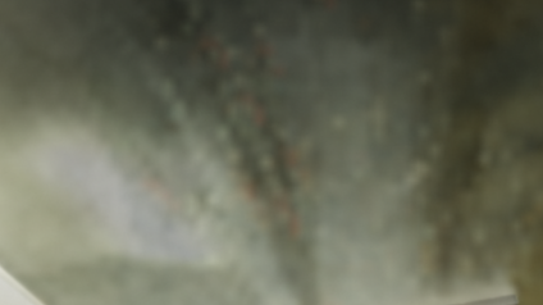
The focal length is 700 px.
Input: Depth estimate for pixel (451, 231), please. Use centimeters.
Output: 9.1cm
Input: How far is pixel (42, 107) away from pixel (520, 39), in centimeters?
Output: 4.3cm
Input: Need to know the nearer one: pixel (170, 150) or pixel (459, 287).
Output: pixel (170, 150)
Input: What's the depth to pixel (520, 39), in centimeters?
Output: 6.1cm
Input: Pixel (80, 283) vs pixel (199, 124): is the first one farther from the camera?
Output: yep
Input: What's the depth of pixel (42, 107) in this frame, in centimeters?
Output: 6.5cm
